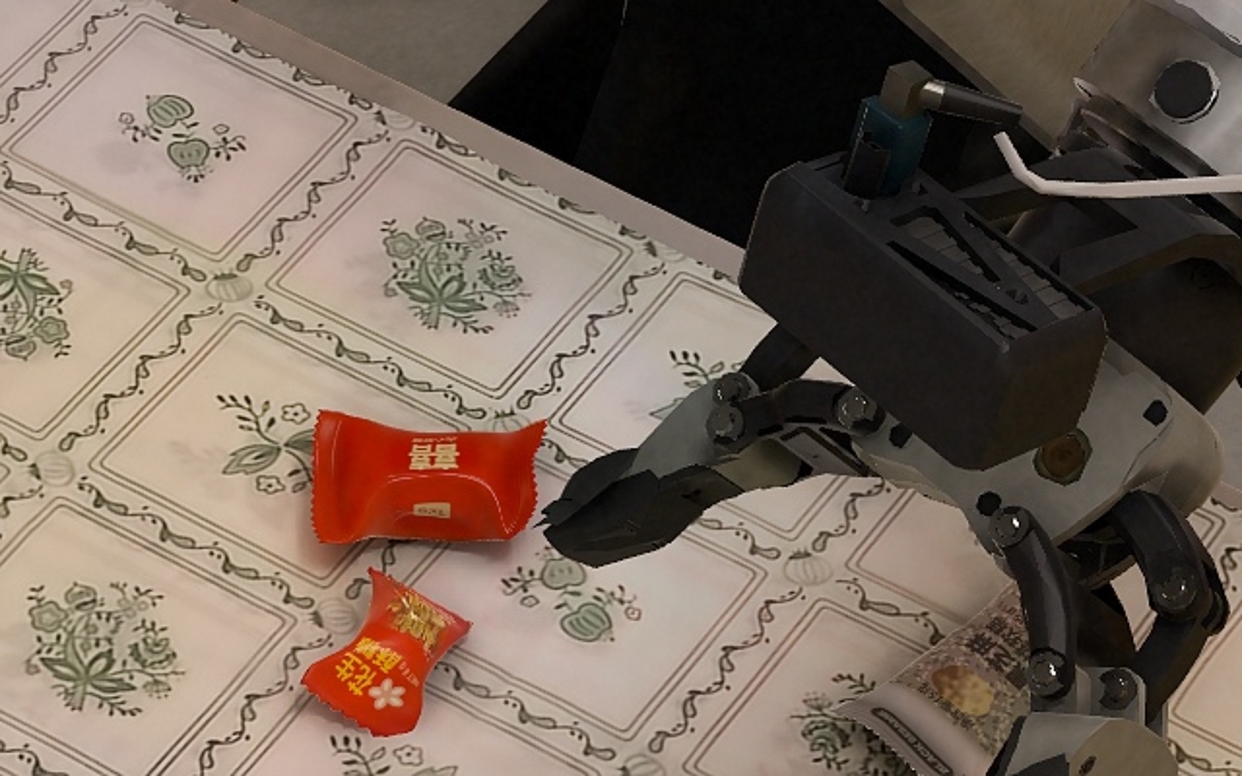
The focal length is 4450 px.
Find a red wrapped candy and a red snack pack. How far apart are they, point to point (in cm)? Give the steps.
Red wrapped candy: pixel (392, 637), depth ≈ 121.9 cm
Red snack pack: pixel (416, 480), depth ≈ 124.8 cm
Difference across the image ≈ 4.3 cm
Depth difference = 124.8 − 121.9 = 2.9 cm
Distance = √(difference across the image² + depth difference²) = √(4.3² + 2.9²) = 5.2 cm
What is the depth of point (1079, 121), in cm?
96.1
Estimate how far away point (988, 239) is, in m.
0.854
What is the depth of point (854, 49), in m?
1.815
